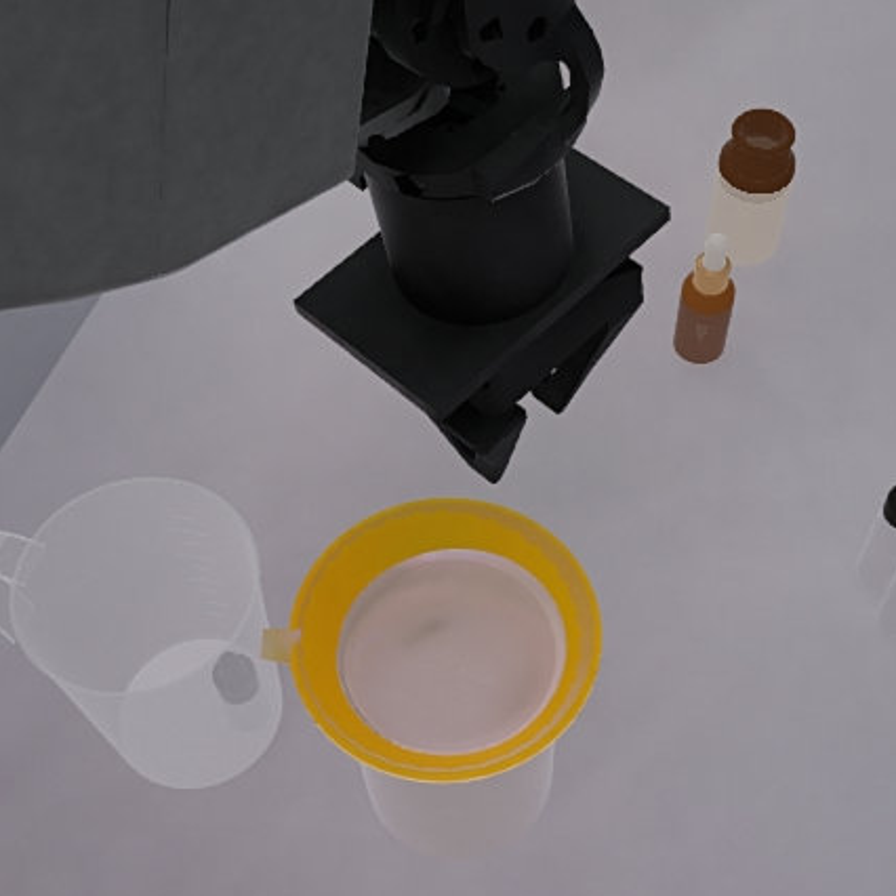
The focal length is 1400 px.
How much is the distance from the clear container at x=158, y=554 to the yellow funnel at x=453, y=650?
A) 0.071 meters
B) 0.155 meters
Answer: B
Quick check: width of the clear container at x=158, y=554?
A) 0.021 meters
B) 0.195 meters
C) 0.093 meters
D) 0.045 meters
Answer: C
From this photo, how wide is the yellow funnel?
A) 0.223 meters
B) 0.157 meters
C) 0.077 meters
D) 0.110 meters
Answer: D
